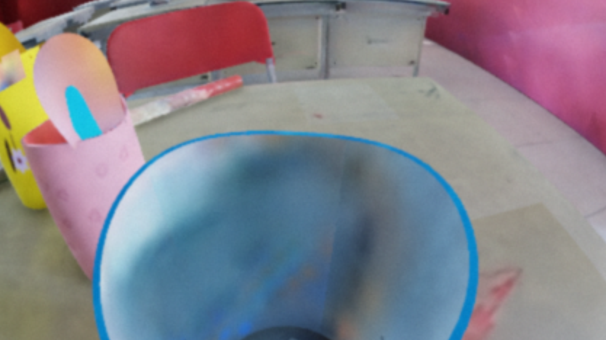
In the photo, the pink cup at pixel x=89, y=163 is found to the left of the gripper.
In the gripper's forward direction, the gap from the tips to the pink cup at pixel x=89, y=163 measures 5.0 centimeters.
